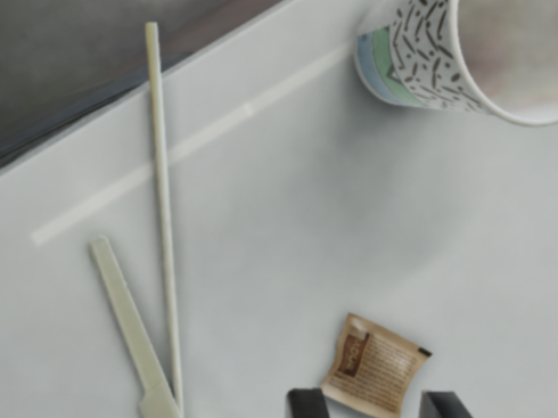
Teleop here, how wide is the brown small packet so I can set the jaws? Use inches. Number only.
1.9
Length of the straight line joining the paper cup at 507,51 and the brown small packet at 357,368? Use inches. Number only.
7.3
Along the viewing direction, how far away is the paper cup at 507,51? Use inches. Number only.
16.9
